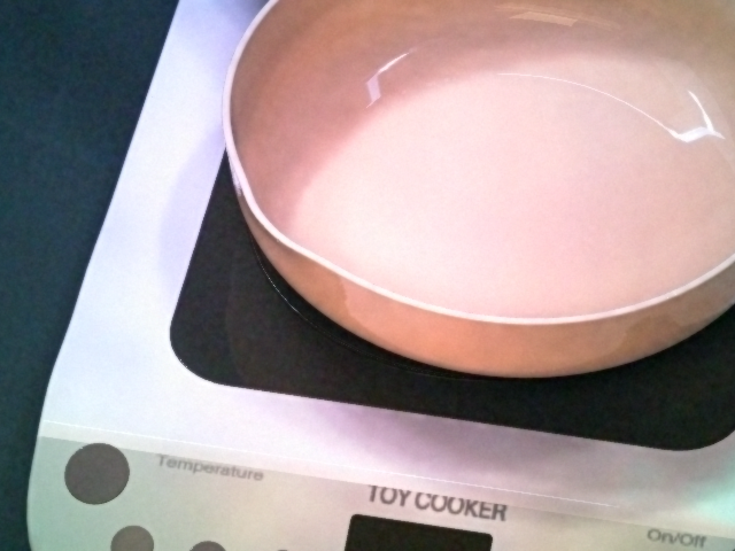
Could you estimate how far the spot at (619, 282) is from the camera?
27.1 inches
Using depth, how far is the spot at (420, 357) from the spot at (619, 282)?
2.0 inches
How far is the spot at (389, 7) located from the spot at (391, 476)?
4.7 inches
